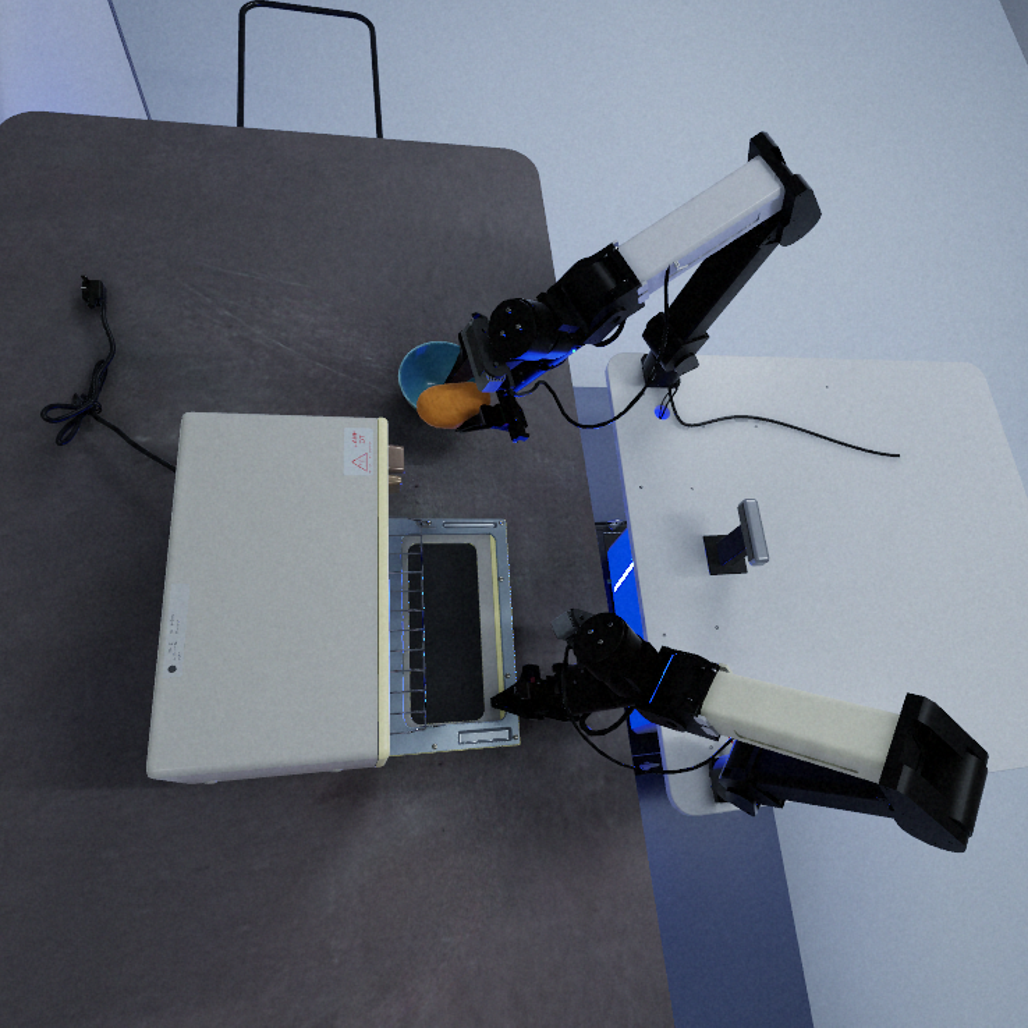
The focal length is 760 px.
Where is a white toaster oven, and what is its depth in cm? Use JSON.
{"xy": [290, 555], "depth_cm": 75.8}
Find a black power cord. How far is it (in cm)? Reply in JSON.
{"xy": [92, 287], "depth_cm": 99.9}
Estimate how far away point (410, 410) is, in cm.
107.4
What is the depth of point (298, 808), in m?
0.857
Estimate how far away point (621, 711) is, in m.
0.988
